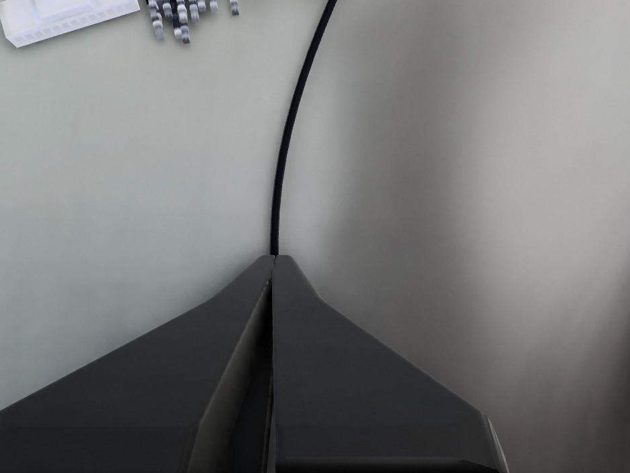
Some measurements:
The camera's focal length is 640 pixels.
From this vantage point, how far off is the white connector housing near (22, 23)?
13.4 centimeters
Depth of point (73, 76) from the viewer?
14.0 centimeters
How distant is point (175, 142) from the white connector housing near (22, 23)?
4.0 centimeters
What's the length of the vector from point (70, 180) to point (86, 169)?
0.4 centimeters
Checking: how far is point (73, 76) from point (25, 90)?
1.1 centimeters
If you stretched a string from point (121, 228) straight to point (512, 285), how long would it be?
8.3 centimeters
